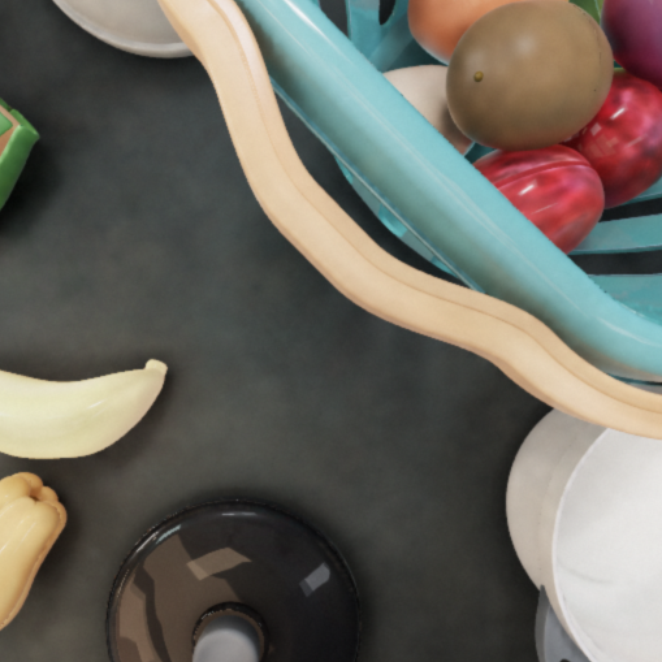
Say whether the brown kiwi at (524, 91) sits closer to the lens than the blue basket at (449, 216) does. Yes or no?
no
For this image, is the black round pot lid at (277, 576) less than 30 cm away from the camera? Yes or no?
yes
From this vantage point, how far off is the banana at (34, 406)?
17.6 cm
